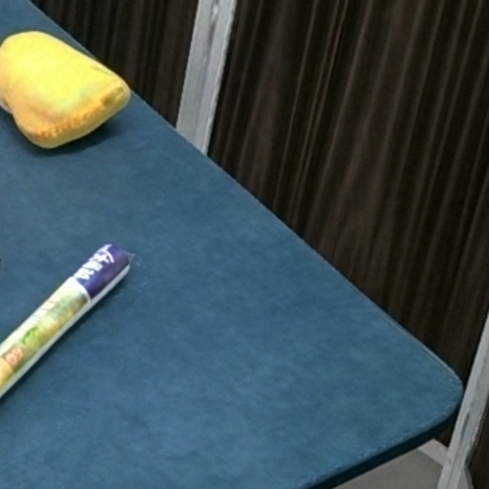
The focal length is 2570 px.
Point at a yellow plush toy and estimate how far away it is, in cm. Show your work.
Pixel: (34, 81)
Opposite edges: (14, 35), (92, 130)
Span in the image = √((92 − 14)² + (130 − 35)²) = 123 px
Actual span ≈ 14.7 cm
Distance from the camera = focal length × actual span / span in the image = 2570 × 14.7 / 123 = 307.1 cm
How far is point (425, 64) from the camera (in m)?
3.31
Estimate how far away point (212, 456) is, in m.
2.58
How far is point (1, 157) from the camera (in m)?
2.89
